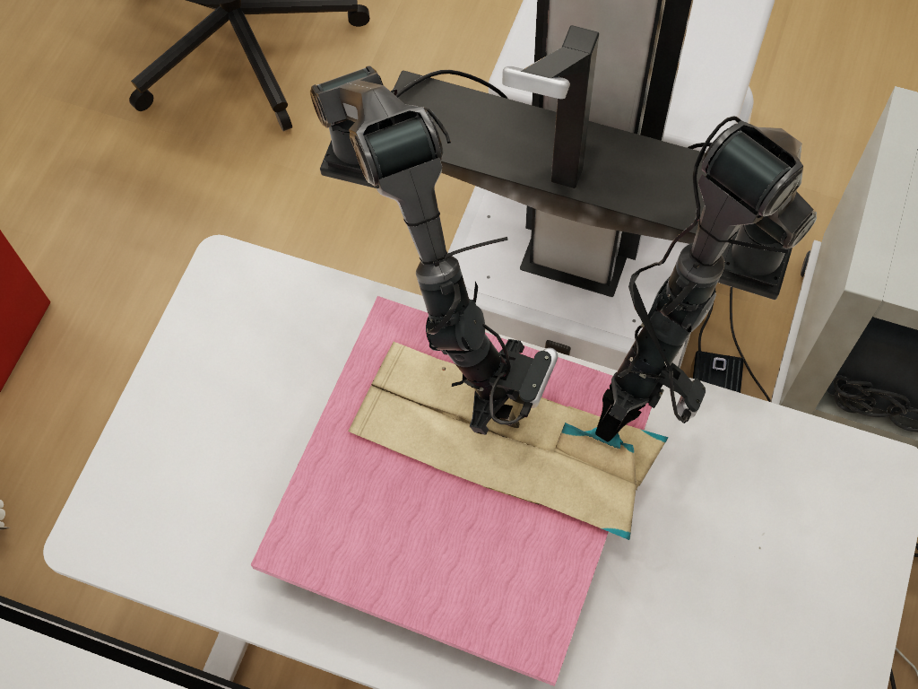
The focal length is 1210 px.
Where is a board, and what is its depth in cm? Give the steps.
Position in the image: (409, 509)
Edges: (313, 430), (604, 543)
Apparent size = sqrt((604 - 313)**2 + (543 - 430)**2) = 312 px
Real size ~ 44.7 cm
Distance = focal length * real size / apparent size = 1210 * 44.7 / 312 = 173.4 cm
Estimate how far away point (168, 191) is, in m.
2.93
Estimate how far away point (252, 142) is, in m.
2.98
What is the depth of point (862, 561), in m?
1.74
